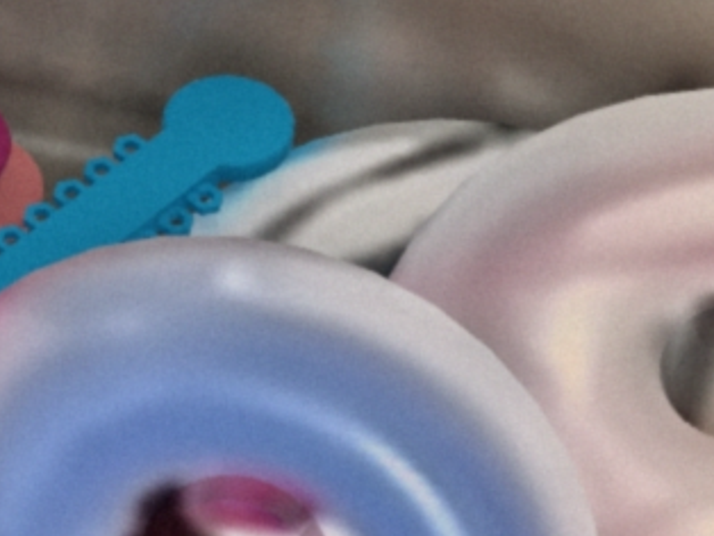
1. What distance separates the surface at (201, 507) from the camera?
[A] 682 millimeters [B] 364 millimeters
B
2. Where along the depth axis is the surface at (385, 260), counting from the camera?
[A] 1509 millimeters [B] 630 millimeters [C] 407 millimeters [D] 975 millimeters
C
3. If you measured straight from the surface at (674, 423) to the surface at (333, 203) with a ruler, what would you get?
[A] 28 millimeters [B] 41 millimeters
B
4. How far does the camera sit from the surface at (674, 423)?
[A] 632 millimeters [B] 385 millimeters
B
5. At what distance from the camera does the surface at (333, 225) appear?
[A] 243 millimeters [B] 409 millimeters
B
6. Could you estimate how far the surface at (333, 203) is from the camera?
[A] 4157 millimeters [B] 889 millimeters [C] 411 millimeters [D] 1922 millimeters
C
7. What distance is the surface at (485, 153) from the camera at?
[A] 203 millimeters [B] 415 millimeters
B
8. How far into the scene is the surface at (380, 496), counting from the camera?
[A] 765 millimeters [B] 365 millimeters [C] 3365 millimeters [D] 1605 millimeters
B
